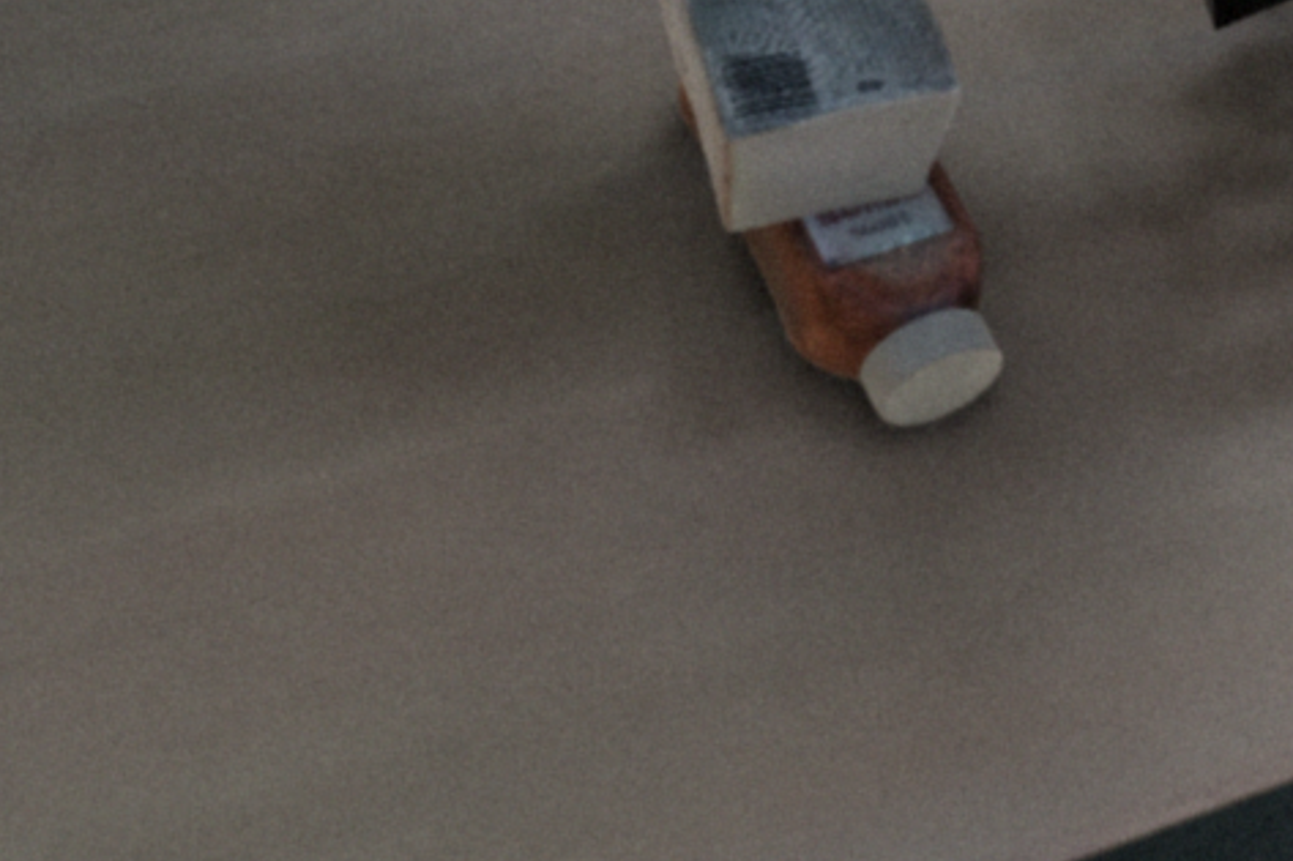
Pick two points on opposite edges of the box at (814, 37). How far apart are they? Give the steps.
True size ≈ 7.6 cm
Endpoints: (681, 77), (926, 5)
Size in the image = sqrt((926 - 681)^2 + (77 - 5)^2) = 255 px
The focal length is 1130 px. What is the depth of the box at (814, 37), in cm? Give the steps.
Depth = focal length * true size / size in the image = 1130 * 7.6 / 255 = 33.7 cm
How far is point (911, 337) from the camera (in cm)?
33.4
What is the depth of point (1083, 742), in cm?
32.6
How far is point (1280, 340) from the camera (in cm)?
38.6
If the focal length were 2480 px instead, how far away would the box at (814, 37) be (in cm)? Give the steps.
Depth = focal length * true size / size in the image = 2480 * 7.6 / 255 = 73.9 cm
